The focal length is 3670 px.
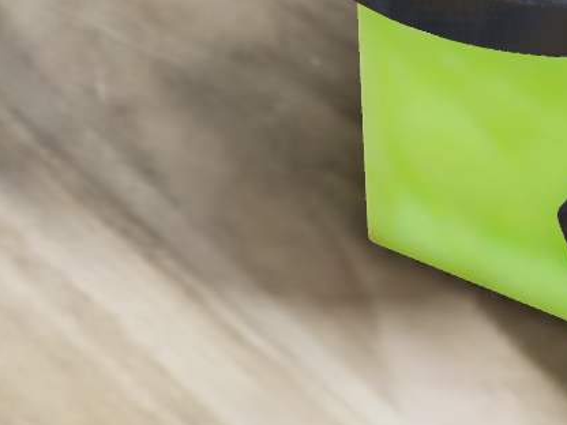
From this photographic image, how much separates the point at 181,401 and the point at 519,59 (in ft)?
0.215

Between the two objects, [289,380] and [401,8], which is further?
[289,380]

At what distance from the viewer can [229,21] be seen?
0.567m

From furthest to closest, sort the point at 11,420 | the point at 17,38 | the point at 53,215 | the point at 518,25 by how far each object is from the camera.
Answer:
the point at 17,38, the point at 53,215, the point at 11,420, the point at 518,25

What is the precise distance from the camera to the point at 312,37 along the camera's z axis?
1.847ft

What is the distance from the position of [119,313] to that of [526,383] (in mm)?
59

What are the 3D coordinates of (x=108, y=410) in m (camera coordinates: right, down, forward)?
(-0.024, 0.027, 0.497)

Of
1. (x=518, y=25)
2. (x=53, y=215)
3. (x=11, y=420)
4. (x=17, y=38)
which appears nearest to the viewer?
(x=518, y=25)

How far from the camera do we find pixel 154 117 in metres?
0.549

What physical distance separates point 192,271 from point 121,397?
0.028 m

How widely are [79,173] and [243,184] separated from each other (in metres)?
0.024

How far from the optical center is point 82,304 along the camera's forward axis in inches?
20.28

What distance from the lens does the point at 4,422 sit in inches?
19.53

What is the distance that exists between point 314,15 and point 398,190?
0.062 m

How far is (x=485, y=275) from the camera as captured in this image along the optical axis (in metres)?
0.512

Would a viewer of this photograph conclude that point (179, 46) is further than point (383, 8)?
Yes

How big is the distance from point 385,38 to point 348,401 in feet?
0.162

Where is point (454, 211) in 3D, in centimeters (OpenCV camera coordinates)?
(2.4, 0.0, 50.8)

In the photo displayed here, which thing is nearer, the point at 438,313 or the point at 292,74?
the point at 438,313

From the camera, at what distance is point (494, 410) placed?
0.493 m

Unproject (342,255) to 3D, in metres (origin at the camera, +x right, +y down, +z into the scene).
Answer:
(0.008, 0.006, 0.521)

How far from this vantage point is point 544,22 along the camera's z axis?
46.0 centimetres

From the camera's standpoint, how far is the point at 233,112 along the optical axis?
1.800 ft
